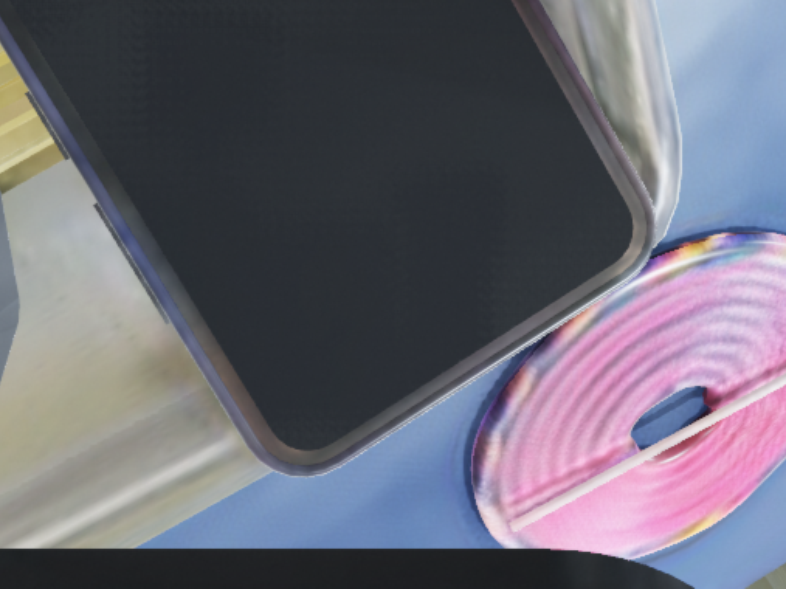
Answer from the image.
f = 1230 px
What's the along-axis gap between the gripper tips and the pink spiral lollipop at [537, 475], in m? It's 0.226 m.
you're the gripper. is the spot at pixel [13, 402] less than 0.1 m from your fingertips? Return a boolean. false
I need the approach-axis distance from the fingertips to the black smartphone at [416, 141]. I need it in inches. The black smartphone at [416, 141] is 3.3 in ahead.
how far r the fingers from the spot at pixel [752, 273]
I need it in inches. Approximately 11.8 in.
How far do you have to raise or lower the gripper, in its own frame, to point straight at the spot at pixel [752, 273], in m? In the gripper's own frame, the vertical correction needed to align with the spot at pixel [752, 273] is 0.148 m down.
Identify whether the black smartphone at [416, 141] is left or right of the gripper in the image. My answer: left.
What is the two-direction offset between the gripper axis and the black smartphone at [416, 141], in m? The gripper should go 0.010 m to the left and 0.028 m down.
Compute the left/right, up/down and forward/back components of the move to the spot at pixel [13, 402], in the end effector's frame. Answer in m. The fingertips will meet the spot at pixel [13, 402] after a gripper-frame move of 0.084 m to the left, 0.080 m down and 0.085 m forward.
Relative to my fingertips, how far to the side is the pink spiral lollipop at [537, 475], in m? Close to 0.023 m to the right.
